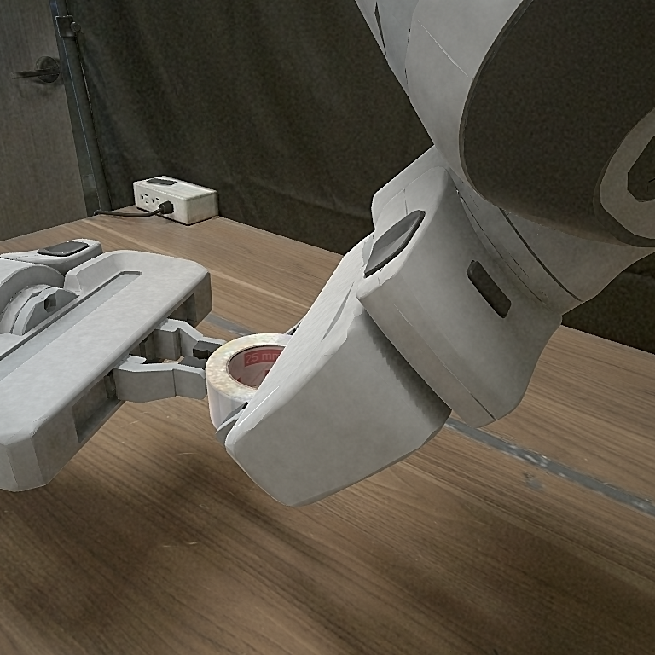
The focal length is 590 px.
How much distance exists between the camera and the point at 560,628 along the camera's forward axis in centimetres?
37.7

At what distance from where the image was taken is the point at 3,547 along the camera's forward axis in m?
0.417

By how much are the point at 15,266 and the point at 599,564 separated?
0.436 meters

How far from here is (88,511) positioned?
448 millimetres

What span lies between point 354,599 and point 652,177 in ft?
1.118

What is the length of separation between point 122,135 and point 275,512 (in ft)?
2.875

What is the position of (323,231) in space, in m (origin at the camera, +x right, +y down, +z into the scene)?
(-0.006, -0.149, 0.915)

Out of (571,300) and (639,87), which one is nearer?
(639,87)

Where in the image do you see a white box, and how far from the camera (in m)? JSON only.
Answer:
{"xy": [192, 199], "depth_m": 0.973}

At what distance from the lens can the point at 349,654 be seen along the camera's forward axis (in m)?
0.357

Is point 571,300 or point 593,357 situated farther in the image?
point 593,357

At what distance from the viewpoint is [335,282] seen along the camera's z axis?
0.313 meters

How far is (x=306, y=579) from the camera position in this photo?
40.2cm

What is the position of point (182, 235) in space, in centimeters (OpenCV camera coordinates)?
(-23.4, -14.8, 95.0)

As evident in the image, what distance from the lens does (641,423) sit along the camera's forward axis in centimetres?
56.5

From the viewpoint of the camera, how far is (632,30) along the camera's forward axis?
0.103 m

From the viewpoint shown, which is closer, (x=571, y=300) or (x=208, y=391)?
(x=571, y=300)

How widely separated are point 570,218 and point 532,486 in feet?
1.299
